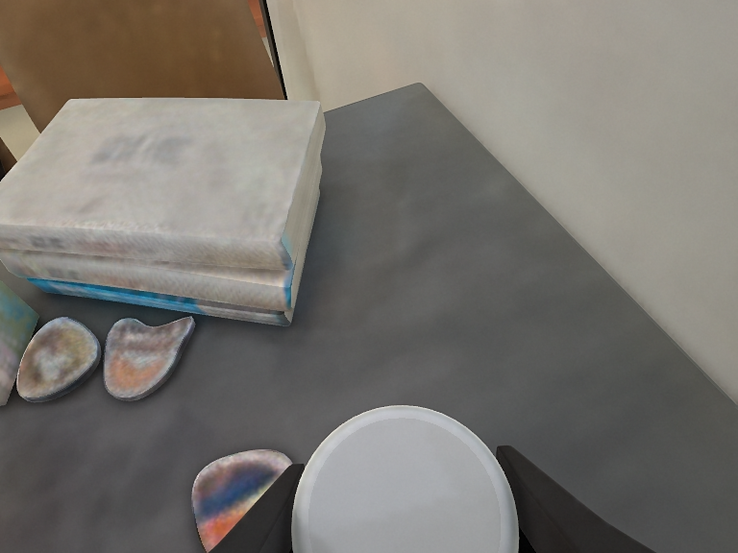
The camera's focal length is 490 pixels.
**Question:** Is the spot at x=589, y=494 more than 21 centimeters from where the picture was taken? Answer in JSON.
**Answer:** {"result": true}

**Question:** Tell me the distance from the viewpoint to the spot at x=280, y=134. (Unit: cm) Answer in JSON.
**Answer:** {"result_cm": 38.4}

**Question:** Please give distance of the spot at x=332, y=526 from the spot at x=99, y=200. (Unit: cm) Answer in JSON.
**Answer:** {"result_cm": 34.1}

**Question:** Can you tell if the spot at x=99, y=200 is closer to the camera than the spot at x=419, y=504? Answer in JSON.
**Answer:** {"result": false}

**Question:** Next: the spot at x=332, y=526 or the spot at x=263, y=340, which is closer to the camera? Answer in JSON.
**Answer:** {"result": "spot at x=332, y=526"}

**Question:** Distance from camera to the spot at x=307, y=533: does it exceed 10 centimeters? Answer in JSON.
**Answer:** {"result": false}

**Question:** what's the real distance the spot at x=280, y=134 to the spot at x=419, y=504
(Unit: cm) Answer in JSON.
**Answer:** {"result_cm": 34.3}

